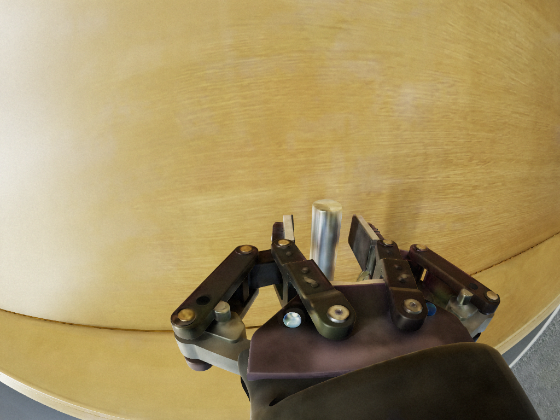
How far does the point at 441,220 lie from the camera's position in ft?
0.737

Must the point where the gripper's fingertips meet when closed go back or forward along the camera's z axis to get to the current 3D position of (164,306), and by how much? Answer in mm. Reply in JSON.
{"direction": "forward", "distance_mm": 62}

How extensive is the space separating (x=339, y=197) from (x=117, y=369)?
294 millimetres

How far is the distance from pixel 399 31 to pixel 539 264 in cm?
45.3

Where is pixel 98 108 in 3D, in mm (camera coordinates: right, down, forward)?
(-138, -77, 140)

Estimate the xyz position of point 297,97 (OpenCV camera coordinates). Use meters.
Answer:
(0.012, -0.078, 0.160)

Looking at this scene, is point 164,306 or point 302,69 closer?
point 302,69

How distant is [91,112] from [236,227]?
153mm

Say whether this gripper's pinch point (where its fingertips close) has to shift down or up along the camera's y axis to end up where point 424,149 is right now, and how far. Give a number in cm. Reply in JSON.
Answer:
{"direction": "up", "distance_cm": 6.6}

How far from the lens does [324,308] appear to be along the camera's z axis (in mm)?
69

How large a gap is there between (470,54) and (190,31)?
0.242 meters

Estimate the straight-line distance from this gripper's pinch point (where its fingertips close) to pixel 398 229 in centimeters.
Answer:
10.2

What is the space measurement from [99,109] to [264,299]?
229 mm

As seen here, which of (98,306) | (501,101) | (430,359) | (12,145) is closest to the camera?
(430,359)

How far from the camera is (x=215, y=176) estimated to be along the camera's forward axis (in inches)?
7.00

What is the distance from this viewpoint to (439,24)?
137 millimetres

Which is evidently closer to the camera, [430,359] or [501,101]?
[430,359]

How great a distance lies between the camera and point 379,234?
0.142m

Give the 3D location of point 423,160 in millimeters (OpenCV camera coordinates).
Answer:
(128, -44, 192)

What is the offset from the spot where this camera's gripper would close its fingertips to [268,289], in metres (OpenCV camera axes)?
(-0.040, 0.066, 0.065)

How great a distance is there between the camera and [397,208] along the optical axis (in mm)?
210

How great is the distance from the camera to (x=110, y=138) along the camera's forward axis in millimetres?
152

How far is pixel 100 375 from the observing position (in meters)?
0.178

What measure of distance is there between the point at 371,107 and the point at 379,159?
4.4cm

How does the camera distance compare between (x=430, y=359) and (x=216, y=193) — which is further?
(x=216, y=193)

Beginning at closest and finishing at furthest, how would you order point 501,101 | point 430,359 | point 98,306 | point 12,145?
point 430,359 < point 12,145 < point 501,101 < point 98,306

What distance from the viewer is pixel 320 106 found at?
0.538 ft
